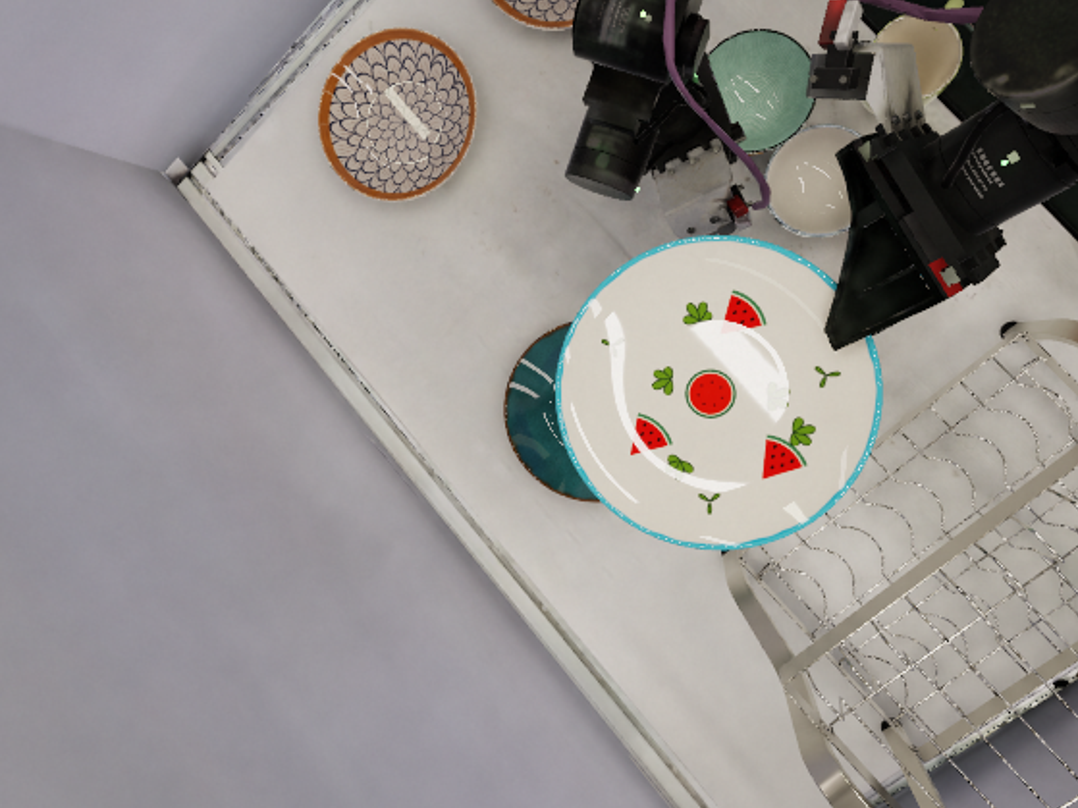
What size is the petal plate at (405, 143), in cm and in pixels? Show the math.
Physical size ≈ 20.5 cm
Edge pixels: (398, 27), (398, 202)
Apparent size = 202 - 27 = 175 px
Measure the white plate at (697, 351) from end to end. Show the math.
Physical size ≈ 20.8 cm
Edge pixels: (555, 392), (883, 392)
Apparent size = 883 - 555 = 328 px
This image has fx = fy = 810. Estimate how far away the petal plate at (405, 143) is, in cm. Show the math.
Distance = focal length * physical size / apparent size = 810 * 20.5 / 175 = 94.9 cm
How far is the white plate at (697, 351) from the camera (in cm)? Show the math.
Distance = focal length * physical size / apparent size = 810 * 20.8 / 328 = 51.4 cm
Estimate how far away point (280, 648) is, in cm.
64.0
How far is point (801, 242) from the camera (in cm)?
90.1
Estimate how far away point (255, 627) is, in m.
0.634
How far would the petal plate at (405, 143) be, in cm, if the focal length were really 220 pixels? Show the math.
Distance = focal length * physical size / apparent size = 220 * 20.5 / 175 = 25.8 cm
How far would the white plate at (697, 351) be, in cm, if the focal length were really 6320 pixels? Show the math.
Distance = focal length * physical size / apparent size = 6320 * 20.8 / 328 = 400.8 cm
